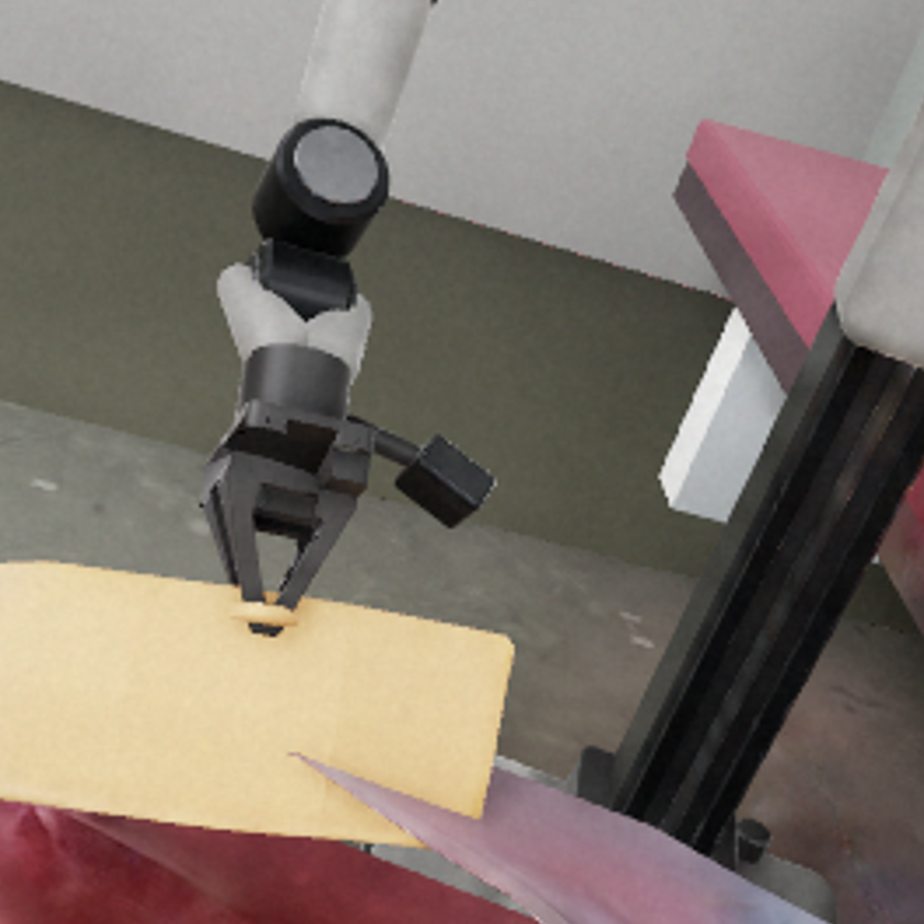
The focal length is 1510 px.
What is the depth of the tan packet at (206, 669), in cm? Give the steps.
Actual size ~ 11.6 cm
Edge pixels: (186, 825), (218, 585)
Size in the image = sqrt((218 - 186)**2 + (825 - 585)**2) = 242 px
Depth = focal length * actual size / size in the image = 1510 * 11.6 / 242 = 72.4 cm
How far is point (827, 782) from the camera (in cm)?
205.8
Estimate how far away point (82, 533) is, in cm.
199.0
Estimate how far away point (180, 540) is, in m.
2.051
